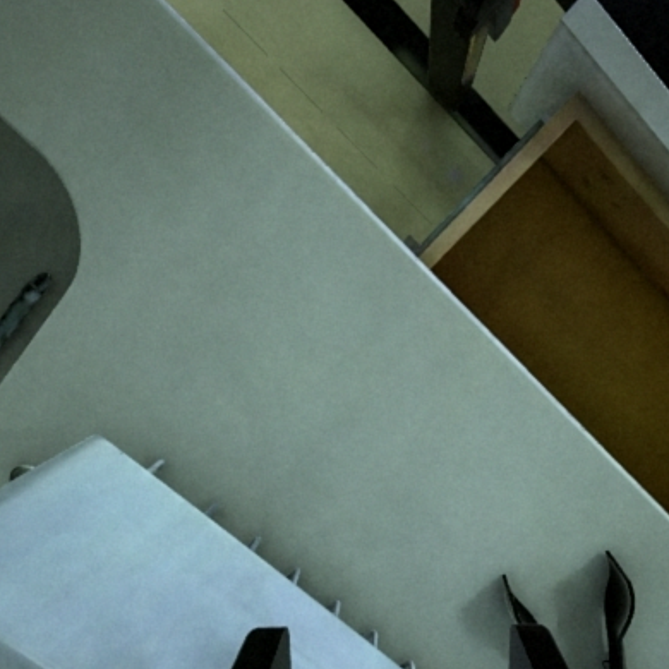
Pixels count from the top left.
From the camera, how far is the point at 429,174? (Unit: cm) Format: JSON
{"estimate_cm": 100.5}
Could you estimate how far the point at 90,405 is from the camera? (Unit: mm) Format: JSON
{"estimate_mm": 287}
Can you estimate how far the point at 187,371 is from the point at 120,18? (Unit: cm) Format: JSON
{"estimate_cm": 17.9}
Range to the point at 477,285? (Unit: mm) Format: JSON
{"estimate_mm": 379}
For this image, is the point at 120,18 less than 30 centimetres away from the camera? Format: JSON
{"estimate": true}
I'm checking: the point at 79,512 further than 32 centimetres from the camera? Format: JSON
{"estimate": false}
